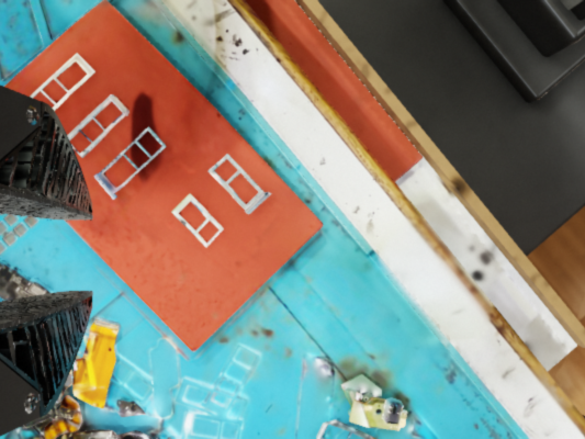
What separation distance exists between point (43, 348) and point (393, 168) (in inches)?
10.54

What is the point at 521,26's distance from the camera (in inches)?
30.86

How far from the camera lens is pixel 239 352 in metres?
0.331

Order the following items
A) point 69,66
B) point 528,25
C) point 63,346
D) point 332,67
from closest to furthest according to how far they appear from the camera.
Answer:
1. point 63,346
2. point 69,66
3. point 332,67
4. point 528,25

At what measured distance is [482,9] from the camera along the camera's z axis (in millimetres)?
788

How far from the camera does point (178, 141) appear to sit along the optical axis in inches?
12.66

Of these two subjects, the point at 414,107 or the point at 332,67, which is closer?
the point at 332,67

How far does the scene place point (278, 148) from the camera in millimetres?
330

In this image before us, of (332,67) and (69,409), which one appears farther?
(332,67)

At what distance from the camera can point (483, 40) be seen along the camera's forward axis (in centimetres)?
79.7

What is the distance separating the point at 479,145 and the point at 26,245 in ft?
2.153

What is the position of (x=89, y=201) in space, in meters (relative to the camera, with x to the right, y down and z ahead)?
(-0.066, -0.006, 0.190)

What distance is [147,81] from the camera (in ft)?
1.050

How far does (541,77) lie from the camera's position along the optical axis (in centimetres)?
79.2

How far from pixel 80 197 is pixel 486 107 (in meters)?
0.742

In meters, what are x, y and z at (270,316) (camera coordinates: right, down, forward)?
(-0.013, 0.055, 0.331)

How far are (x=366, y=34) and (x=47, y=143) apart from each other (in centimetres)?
71.8
